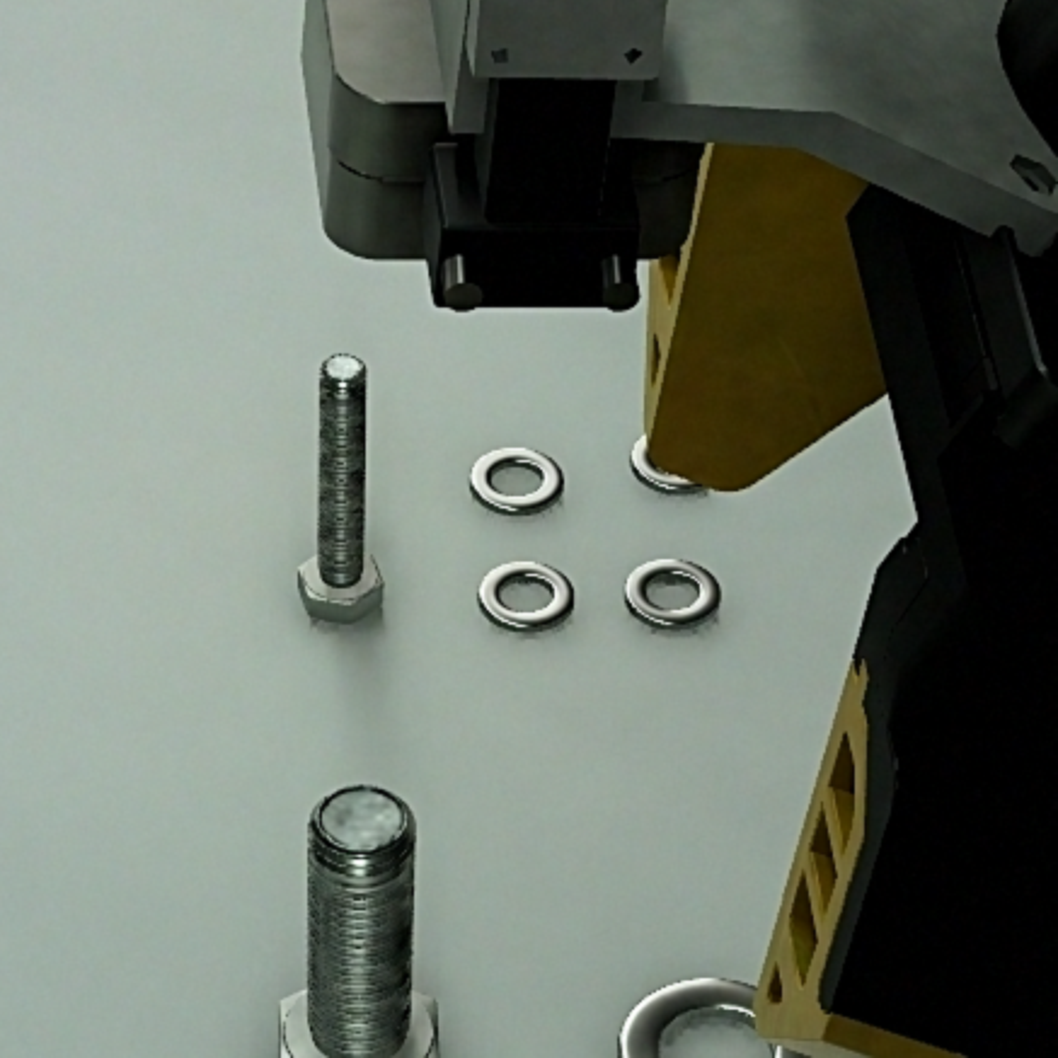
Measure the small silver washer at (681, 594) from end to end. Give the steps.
Actual size ≈ 2.0 cm
Endpoints: (625, 594), (721, 594)
Apparent size = 721 - 625 = 96 px
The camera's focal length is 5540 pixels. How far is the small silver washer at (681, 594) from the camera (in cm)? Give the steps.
Distance = focal length · actual size / apparent size = 5540 · 2.0 / 96 = 115.4 cm
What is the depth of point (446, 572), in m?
1.14
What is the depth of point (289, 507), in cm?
115.6
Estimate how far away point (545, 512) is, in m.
1.16
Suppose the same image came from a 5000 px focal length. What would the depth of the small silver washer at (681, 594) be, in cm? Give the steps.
Distance = focal length · actual size / apparent size = 5000 · 2.0 / 96 = 104.2 cm
